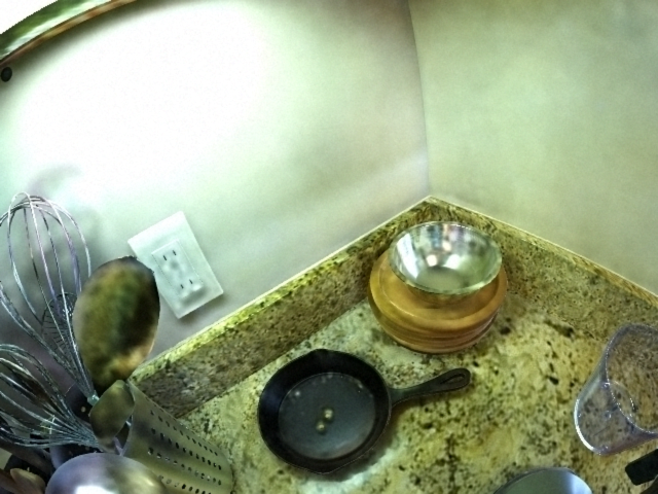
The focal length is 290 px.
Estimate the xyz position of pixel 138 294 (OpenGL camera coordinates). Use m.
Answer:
(-0.110, -0.027, -0.137)

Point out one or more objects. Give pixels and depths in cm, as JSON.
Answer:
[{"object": "silver metal bowl", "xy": [458, 272], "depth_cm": 36.1}, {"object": "serving spoon", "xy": [117, 331], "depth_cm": 13.6}, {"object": "wooden plate", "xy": [427, 349], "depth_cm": 32.7}, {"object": "utensil", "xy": [117, 395], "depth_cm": 12.9}, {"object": "silver wire whisk", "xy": [90, 396], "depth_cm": 16.1}, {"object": "small black frying pan", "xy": [335, 414], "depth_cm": 30.6}]

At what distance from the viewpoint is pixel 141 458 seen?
14.2cm

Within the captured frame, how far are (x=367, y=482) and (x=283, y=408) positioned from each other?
14.3 cm

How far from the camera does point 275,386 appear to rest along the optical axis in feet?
1.092

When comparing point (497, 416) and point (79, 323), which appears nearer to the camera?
point (79, 323)

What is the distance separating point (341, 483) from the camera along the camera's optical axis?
0.236 meters

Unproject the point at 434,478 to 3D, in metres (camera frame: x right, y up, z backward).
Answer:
(0.112, -0.245, -0.219)

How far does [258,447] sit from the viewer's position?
0.285 m

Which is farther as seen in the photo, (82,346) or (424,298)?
(424,298)

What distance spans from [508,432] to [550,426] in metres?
0.057

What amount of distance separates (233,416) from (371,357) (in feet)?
0.679

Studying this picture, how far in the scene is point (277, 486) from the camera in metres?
0.240

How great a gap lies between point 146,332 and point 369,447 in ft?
0.787

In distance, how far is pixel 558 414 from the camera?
0.223m

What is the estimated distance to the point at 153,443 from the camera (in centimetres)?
16.1

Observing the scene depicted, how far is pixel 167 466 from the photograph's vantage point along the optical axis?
16.3 cm

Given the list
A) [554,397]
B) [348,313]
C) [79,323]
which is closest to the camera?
[79,323]
